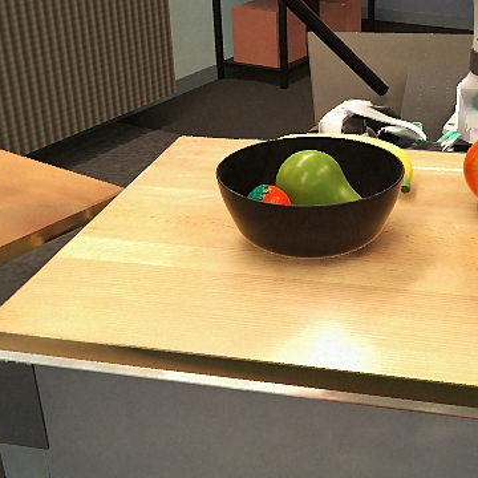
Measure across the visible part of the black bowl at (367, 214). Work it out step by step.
Real size ≈ 15.2 cm
Edges: (222, 197), (398, 197)
Size in the image = 398 - 222 = 176 px
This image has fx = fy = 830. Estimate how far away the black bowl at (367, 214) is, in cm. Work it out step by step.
Depth = focal length * real size / size in the image = 830 * 15.2 / 176 = 71.7 cm
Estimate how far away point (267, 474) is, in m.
0.637
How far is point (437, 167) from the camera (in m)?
0.928
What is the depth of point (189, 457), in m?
0.647
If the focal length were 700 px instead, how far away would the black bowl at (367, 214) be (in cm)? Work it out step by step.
Depth = focal length * real size / size in the image = 700 * 15.2 / 176 = 60.5 cm
